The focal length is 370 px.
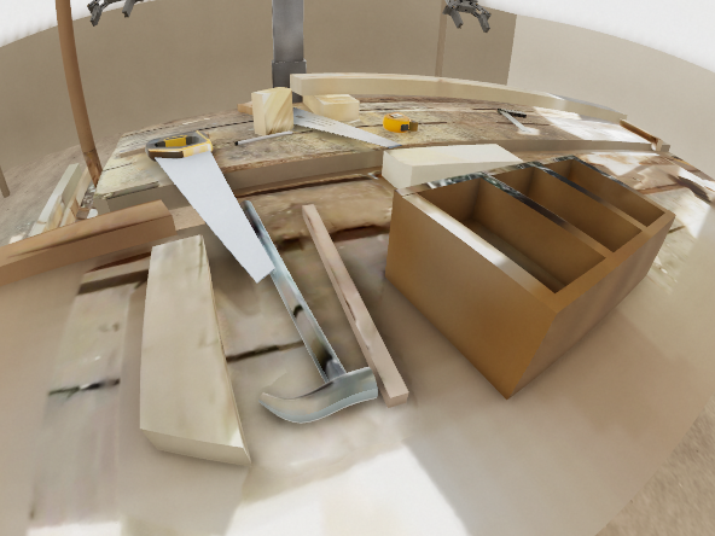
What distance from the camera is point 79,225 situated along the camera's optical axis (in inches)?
19.16

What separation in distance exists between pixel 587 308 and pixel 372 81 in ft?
2.76

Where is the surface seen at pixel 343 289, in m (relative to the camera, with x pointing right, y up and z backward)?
(-0.016, -0.024, -0.421)

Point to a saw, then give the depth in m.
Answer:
(210, 191), 0.563 m

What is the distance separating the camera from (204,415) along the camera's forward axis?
0.861 feet

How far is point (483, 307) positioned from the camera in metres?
0.33

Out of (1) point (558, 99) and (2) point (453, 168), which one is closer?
(2) point (453, 168)

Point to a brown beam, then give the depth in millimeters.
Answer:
(3, 268), 400 millimeters

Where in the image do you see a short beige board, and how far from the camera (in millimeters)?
(190, 405), 269 millimeters

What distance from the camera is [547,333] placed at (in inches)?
10.71

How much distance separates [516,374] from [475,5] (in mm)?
1058

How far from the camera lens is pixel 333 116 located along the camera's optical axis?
0.87 m

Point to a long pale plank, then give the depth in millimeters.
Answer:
[571, 104], 1190 millimeters

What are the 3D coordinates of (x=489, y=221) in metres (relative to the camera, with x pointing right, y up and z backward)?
(0.167, 0.059, -0.451)

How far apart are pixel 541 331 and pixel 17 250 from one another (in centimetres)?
71.9

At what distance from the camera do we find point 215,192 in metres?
0.56

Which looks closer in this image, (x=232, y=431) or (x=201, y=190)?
(x=232, y=431)

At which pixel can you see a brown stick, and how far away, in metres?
[370,338], 0.365 metres

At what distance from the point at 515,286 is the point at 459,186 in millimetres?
180

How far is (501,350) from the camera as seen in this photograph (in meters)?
0.32

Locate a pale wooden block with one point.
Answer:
(327, 104)

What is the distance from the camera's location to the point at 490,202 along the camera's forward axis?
0.44 m

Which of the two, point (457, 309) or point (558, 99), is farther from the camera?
point (558, 99)
